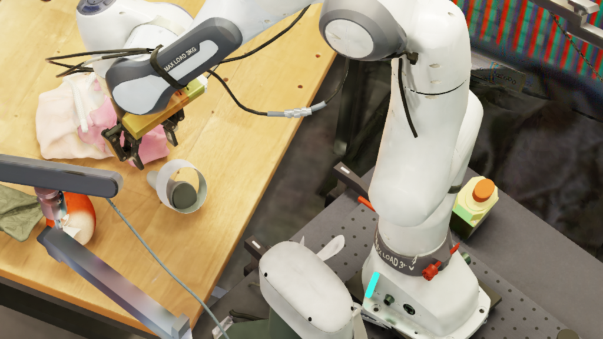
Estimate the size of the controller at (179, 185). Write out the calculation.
Physical size: about 9.3 cm
Edges: (164, 164), (197, 209)
Apparent size = sqrt((197 - 164)^2 + (209 - 164)^2) = 56 px
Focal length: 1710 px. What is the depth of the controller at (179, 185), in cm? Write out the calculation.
Distance = focal length * physical size / apparent size = 1710 * 9.3 / 56 = 284.0 cm
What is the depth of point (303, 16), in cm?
311.3
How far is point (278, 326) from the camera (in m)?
2.658
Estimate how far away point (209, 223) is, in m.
2.823
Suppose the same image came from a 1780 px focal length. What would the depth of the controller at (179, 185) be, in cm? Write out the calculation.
Distance = focal length * physical size / apparent size = 1780 * 9.3 / 56 = 295.6 cm
